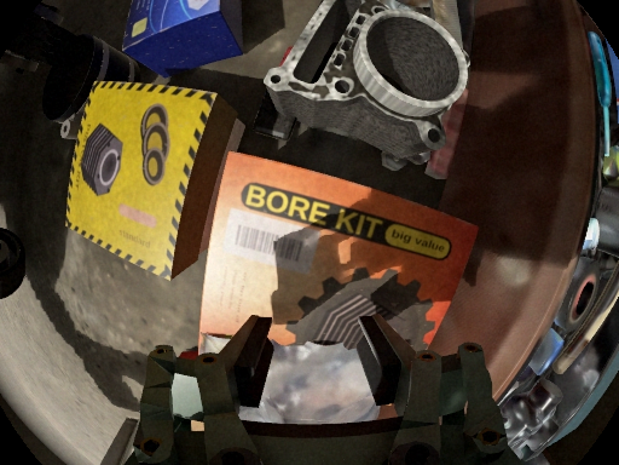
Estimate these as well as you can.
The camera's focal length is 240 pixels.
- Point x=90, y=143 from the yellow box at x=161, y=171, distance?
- around 80 millimeters
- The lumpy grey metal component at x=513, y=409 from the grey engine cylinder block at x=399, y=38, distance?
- around 332 millimeters
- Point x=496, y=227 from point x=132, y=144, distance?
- around 247 millimeters
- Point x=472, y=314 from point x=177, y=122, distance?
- around 222 millimeters
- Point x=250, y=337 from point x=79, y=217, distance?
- around 171 millimeters
